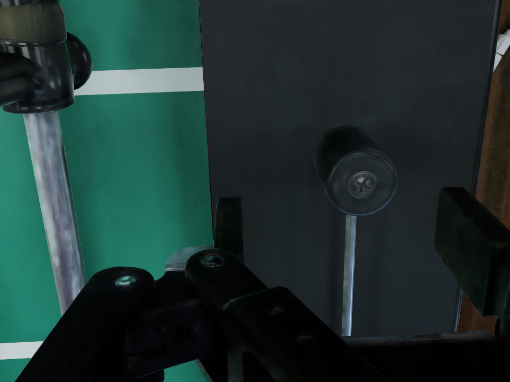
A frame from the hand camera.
The side of the gripper that the dark cylinder is on is the right.
Centering the claw on pixel (285,253) means moving it 0.9 cm left and 4.8 cm down.
Right now, pixel (197,108) is 18.4 cm from the gripper tips.
The axial distance from the jaws to the dark cylinder is 2.8 cm.
